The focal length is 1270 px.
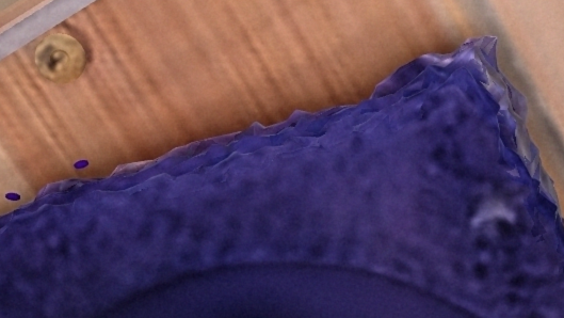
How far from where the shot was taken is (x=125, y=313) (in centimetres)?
17.1

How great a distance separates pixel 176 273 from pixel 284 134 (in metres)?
0.023

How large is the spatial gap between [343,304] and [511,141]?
31 millimetres

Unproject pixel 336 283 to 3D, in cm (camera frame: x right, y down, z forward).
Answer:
(0.7, 1.6, 16.8)

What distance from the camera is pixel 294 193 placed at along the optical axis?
0.161m

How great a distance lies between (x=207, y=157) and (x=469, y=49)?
1.45 inches

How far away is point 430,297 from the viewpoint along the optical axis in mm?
168

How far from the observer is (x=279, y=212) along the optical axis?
16.3 centimetres

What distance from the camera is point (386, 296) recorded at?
0.168m

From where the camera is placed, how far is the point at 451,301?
0.167 m

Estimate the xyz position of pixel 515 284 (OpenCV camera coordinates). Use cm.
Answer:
(3.0, 1.6, 16.6)

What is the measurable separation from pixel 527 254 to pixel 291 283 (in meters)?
0.031

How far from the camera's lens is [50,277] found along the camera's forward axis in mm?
168

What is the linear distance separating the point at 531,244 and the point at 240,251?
0.037m

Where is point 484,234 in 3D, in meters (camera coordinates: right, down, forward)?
(0.026, 0.010, 0.163)

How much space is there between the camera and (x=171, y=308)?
0.170 metres

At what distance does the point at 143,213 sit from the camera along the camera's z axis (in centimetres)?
16.4

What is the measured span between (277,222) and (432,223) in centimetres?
2.0
